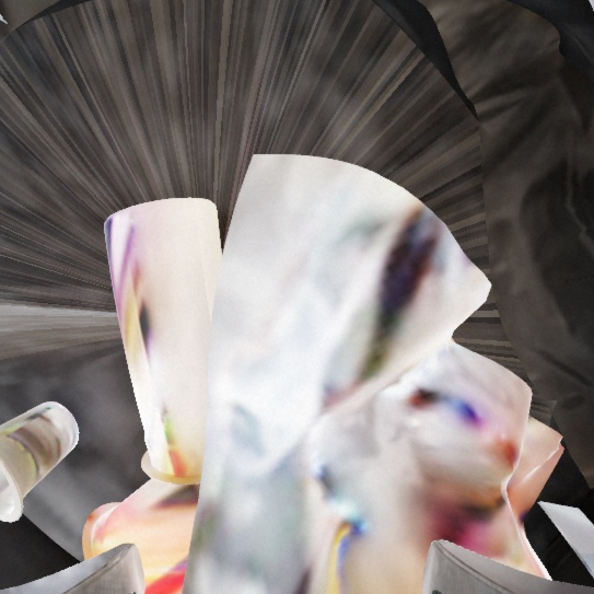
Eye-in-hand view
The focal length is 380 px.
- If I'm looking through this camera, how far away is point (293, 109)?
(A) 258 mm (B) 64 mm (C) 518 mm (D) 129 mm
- D
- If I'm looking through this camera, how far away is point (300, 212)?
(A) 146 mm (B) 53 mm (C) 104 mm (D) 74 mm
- D
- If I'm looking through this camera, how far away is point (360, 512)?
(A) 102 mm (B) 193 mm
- A
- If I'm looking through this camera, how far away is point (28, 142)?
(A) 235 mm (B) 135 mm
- B
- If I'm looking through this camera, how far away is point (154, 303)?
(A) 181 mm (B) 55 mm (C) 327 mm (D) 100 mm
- D
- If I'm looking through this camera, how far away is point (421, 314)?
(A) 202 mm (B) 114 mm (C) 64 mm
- C
